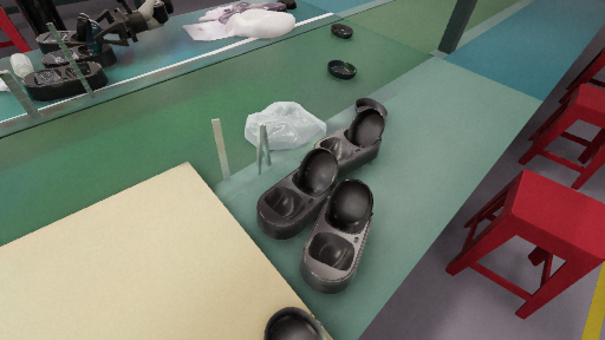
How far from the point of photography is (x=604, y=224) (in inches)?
38.82

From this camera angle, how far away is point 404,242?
1.767 ft

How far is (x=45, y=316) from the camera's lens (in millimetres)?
402

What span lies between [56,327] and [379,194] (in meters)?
0.56

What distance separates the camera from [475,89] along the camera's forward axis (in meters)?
0.93

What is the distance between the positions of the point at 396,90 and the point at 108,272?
82.9 cm

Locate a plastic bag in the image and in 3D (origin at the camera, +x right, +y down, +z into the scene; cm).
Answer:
(284,135), at (-4.2, -8.0, 67.7)

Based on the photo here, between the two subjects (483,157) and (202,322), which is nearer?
(202,322)

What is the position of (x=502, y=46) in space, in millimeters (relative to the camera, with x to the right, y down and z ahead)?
(792, -488, 1174)

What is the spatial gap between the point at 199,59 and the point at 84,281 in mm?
718

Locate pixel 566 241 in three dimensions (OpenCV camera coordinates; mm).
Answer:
(832, 225, 935)

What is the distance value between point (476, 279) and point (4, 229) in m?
1.54

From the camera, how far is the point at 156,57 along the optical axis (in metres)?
0.93

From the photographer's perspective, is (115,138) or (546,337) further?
(546,337)

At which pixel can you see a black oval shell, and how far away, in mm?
[336, 66], 966 mm

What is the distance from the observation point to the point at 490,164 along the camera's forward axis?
697 mm

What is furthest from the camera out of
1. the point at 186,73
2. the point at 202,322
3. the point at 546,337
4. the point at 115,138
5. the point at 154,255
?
the point at 546,337

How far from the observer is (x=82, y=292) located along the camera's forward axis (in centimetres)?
42.7

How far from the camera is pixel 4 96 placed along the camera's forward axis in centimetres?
74.7
